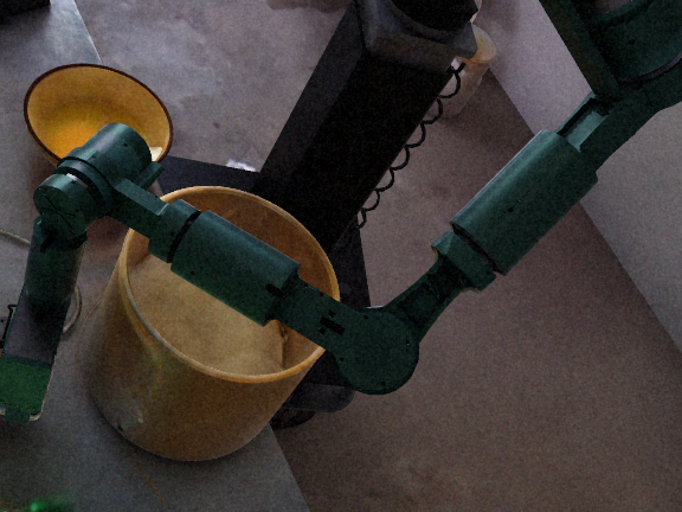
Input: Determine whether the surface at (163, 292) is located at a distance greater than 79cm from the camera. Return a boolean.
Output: true
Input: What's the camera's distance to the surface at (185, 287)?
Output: Estimated at 115.0cm.
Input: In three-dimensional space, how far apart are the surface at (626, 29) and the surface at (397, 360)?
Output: That's roughly 31.7cm.
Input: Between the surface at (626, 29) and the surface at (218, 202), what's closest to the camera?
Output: The surface at (626, 29) is the nearer one.
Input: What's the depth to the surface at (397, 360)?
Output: Approximately 75.7cm.
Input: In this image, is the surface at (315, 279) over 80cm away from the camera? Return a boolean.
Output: true
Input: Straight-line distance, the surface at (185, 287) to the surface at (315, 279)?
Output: Roughly 17.3cm in a straight line.
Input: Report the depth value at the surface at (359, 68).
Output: Estimated at 131.3cm.
